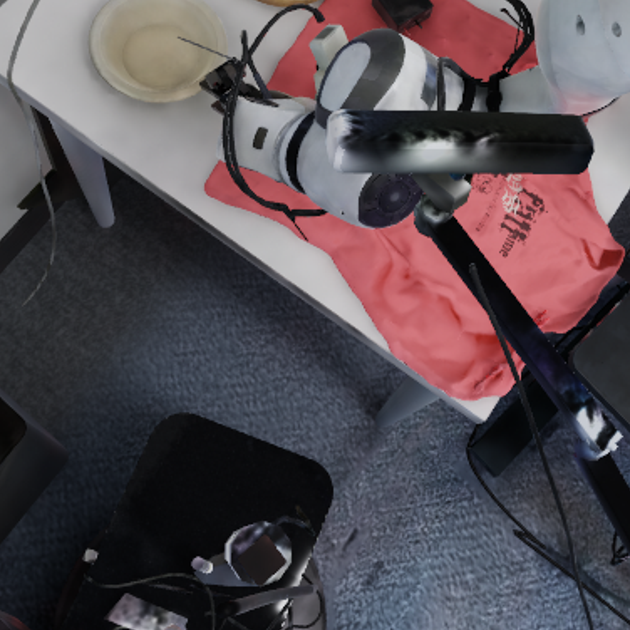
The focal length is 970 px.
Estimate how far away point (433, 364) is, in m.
1.132
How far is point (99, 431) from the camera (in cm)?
172.2
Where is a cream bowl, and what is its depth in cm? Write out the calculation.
Pixel: (123, 39)
Endpoints: (89, 43), (227, 43)
Size in pixels = 227 - 89 = 138 px
Real size: about 15.9 cm
Depth = focal length * real size / size in pixels = 970 * 15.9 / 138 = 111.8 cm
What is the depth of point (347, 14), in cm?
126.9
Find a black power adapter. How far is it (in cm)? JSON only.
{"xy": [406, 7], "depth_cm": 124.8}
